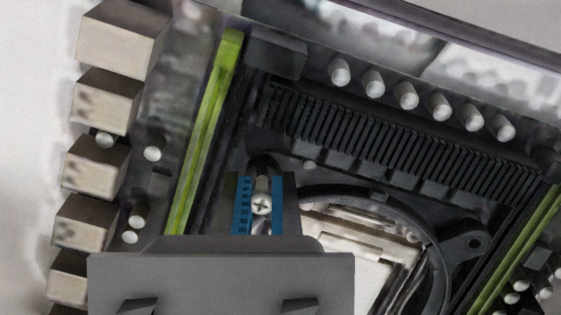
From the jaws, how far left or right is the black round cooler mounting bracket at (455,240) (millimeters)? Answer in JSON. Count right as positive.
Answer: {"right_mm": 67}
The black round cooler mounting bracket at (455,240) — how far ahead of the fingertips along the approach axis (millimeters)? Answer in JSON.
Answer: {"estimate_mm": 11}
